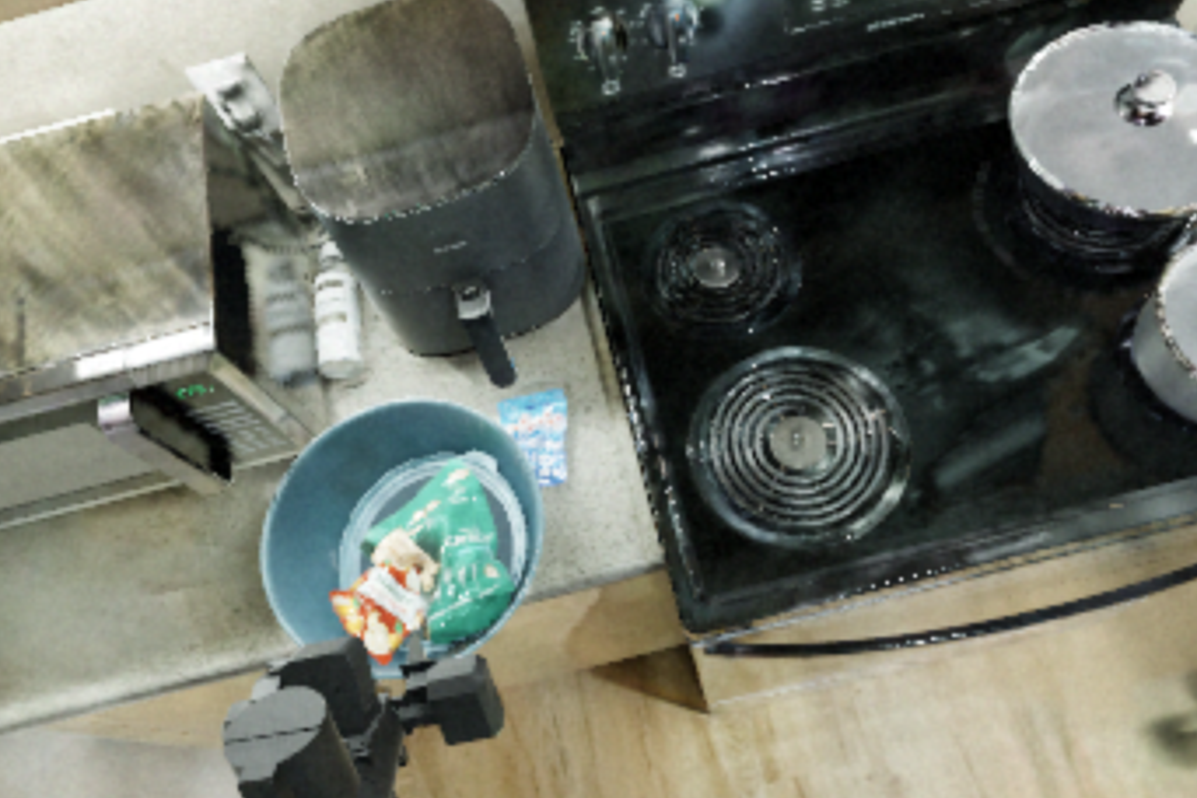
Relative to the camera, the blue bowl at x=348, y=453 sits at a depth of 101 cm.
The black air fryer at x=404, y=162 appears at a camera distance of 89 cm.
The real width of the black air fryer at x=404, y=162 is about 25 cm.
